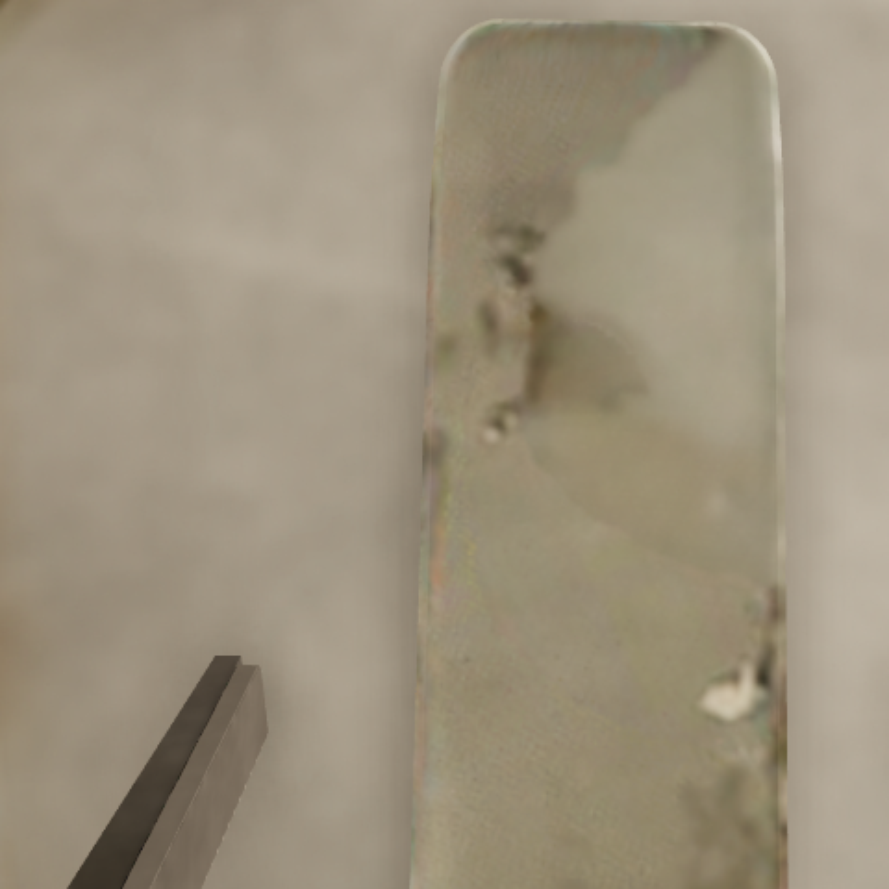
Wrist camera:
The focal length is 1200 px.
The surface at (384, 82): left or right of the hand?
Answer: left
The surface at (12, 321): left or right of the hand?
Answer: left
In the approach direction, what's the distance between the fingertips and the surface at (12, 321)?
Answer: 4.2cm
